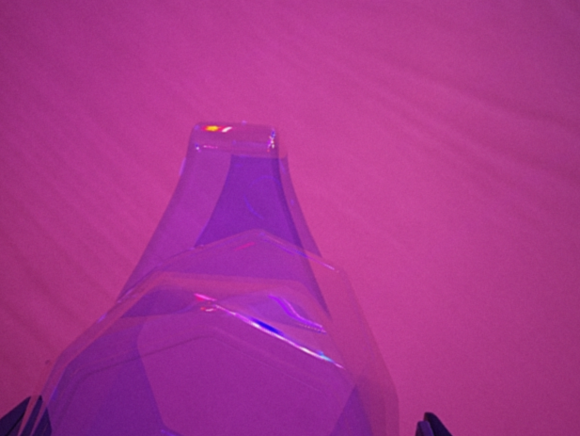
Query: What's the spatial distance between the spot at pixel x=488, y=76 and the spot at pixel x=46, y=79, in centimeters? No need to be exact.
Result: About 17 cm apart.
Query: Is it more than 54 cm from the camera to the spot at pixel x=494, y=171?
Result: No
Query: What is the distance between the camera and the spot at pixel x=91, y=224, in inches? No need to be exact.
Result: Around 9 in.
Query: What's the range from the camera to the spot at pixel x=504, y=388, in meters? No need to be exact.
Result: The depth is 0.22 m.
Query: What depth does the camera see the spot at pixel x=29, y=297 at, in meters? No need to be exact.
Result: Roughly 0.22 m from the viewpoint.
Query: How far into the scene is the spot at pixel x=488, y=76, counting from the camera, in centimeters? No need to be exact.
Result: Roughly 22 cm from the viewpoint.
